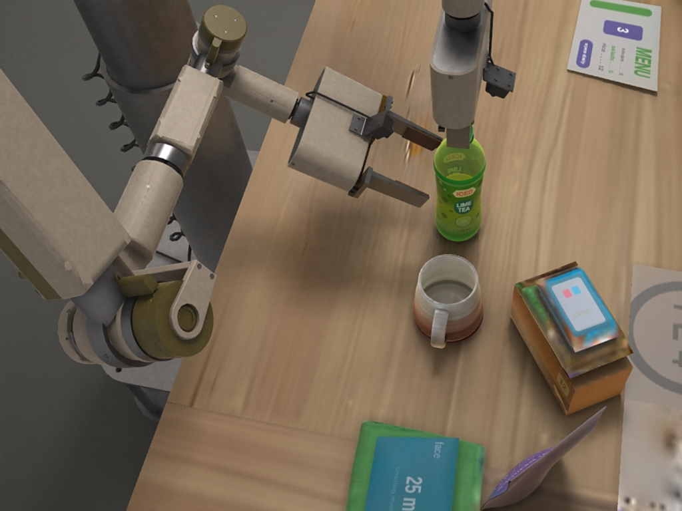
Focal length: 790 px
The camera depth at the surface at (460, 339) is 101.4 centimetres.
Of the green plastic drink bottle at (463, 222) and the purple bag at (517, 486), the one sitting further away is the green plastic drink bottle.
Of the small blue packet at (591, 319) and the white printed sheet at (614, 54), the one in front from the camera's view is the small blue packet.
Relative to the camera, the surface at (621, 509) sits at a depth of 88.3 centimetres.
From the lens, the surface at (151, 394) is about 168.4 centimetres away.
Of the pair the surface at (442, 315) and the surface at (87, 356), the one farther out is the surface at (442, 315).
